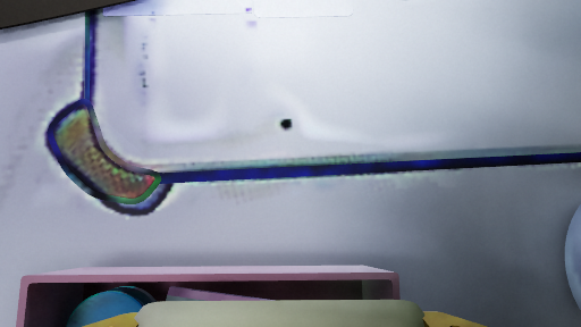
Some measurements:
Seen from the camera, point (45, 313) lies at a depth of 11.2 centimeters.
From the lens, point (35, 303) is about 10.7 centimeters away.
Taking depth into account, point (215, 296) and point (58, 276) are 4.6 centimeters apart.
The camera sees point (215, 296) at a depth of 13.2 centimeters.
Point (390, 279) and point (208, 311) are 5.0 centimeters apart.
